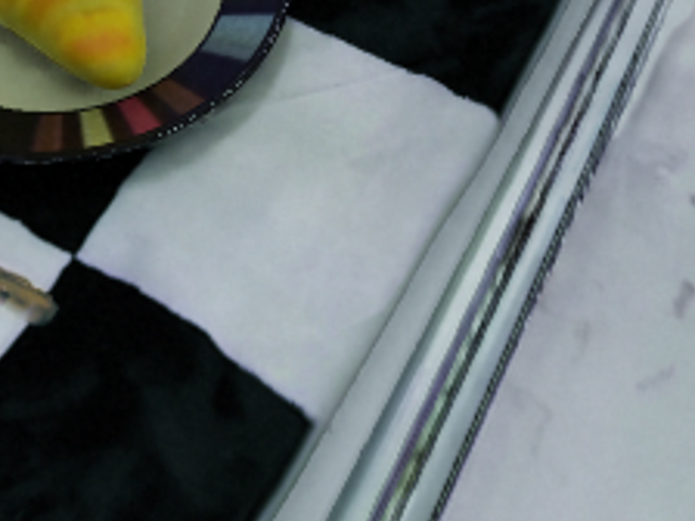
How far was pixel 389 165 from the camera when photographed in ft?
1.296

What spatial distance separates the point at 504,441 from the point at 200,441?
0.364 ft

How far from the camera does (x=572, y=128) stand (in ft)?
1.534

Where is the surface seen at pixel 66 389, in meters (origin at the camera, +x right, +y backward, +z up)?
(-0.105, -0.335, -0.048)

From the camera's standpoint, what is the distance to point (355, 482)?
0.371 m

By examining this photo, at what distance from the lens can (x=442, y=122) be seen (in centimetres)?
40.8

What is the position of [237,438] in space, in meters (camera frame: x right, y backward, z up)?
(-0.041, -0.334, -0.062)

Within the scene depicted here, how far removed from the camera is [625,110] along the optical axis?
437 millimetres

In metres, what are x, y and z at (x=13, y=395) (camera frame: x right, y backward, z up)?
(-0.125, -0.331, -0.051)

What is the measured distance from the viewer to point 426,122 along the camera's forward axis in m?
0.407

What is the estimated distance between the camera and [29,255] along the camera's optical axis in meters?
0.353

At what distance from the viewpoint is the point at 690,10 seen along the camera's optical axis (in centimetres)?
46.6

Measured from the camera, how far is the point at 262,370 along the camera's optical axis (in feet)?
1.137
